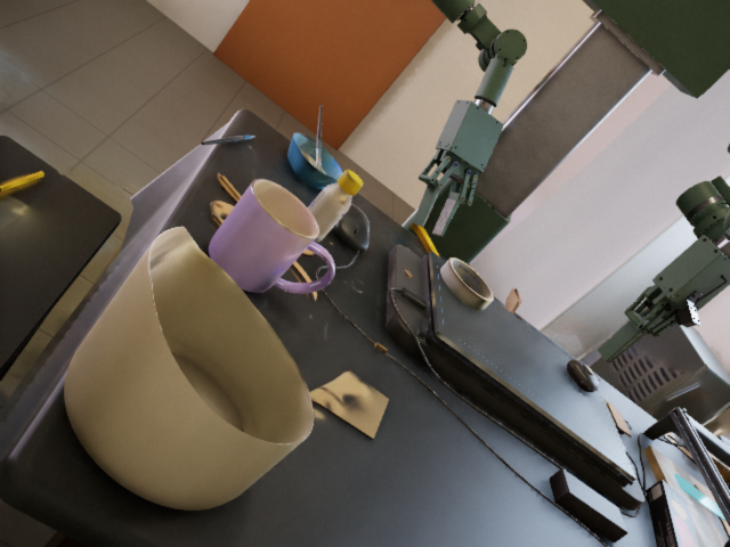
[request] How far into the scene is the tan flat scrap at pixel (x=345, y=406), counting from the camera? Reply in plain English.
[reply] In this image, the depth of the tan flat scrap at pixel (x=345, y=406) is roughly 73.6cm.
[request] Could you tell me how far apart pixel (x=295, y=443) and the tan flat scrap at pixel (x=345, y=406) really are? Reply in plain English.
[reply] The tan flat scrap at pixel (x=345, y=406) lies at a distance from pixel (x=295, y=443) of about 23.7cm.
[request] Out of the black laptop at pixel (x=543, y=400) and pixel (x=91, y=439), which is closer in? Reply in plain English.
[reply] Comparing the black laptop at pixel (x=543, y=400) and pixel (x=91, y=439), the smaller distance from the camera belongs to pixel (x=91, y=439).
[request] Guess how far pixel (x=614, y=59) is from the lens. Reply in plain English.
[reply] Looking through the camera, pixel (x=614, y=59) is about 127.1cm away.
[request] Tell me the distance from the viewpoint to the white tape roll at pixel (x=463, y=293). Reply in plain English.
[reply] The camera sees the white tape roll at pixel (x=463, y=293) at a depth of 104.6cm.
